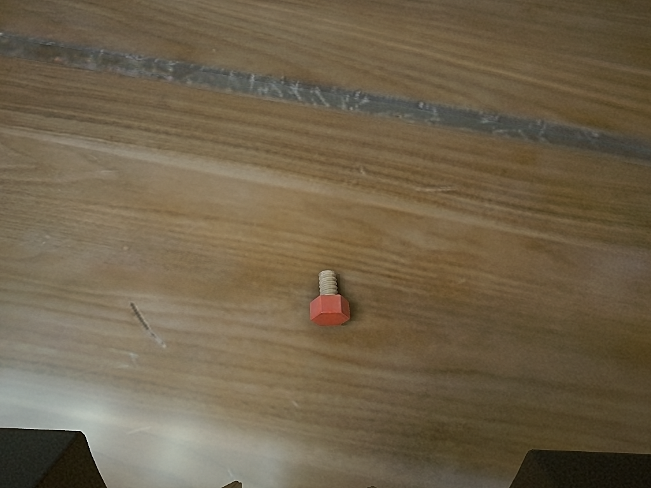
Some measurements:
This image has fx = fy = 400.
Estimate the depth separation of the spot at (573, 78) relative to the red screw at (321, 314). [centimeters] A rough figure will do.
=> Approx. 10 cm
Find the depth of the spot at (370, 103). [centimeters] A rough figure will do.
=> Approx. 33 cm
Roughly how far is the spot at (398, 280) from the red screw at (321, 314) in the actual scene, in centimeters? A rough figure will do.
=> Approx. 6 cm
